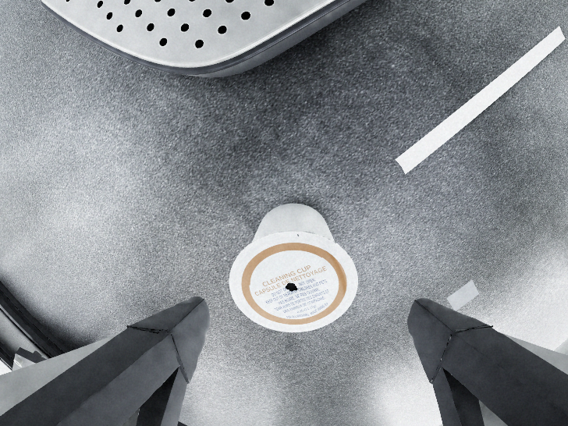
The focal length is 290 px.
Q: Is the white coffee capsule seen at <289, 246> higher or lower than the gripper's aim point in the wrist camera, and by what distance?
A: 1.4 centimeters up
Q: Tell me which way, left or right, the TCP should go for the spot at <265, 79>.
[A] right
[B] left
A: [B] left
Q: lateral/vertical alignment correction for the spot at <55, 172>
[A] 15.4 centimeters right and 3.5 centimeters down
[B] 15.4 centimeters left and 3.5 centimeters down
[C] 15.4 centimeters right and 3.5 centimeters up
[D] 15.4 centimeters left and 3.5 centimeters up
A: [D] 15.4 centimeters left and 3.5 centimeters up
